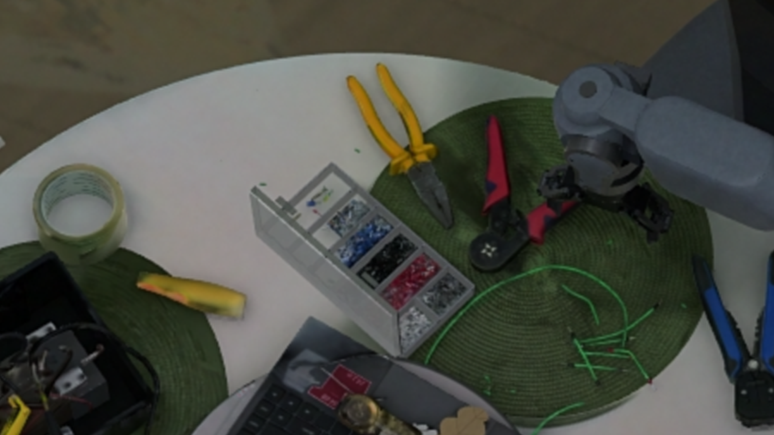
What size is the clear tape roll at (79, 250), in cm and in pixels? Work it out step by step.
True span ≈ 10.8 cm
Edge pixels: (71, 165), (88, 264)
Apparent span = sqrt((88 - 71)^2 + (264 - 165)^2) = 100 px
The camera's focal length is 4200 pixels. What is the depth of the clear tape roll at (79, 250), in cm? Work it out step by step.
Distance = focal length * true span / apparent span = 4200 * 10.8 / 100 = 453.6 cm
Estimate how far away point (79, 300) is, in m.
4.395
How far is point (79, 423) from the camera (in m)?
4.408
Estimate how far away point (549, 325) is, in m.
4.480
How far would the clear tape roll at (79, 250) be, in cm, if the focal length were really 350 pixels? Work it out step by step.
Distance = focal length * true span / apparent span = 350 * 10.8 / 100 = 37.8 cm
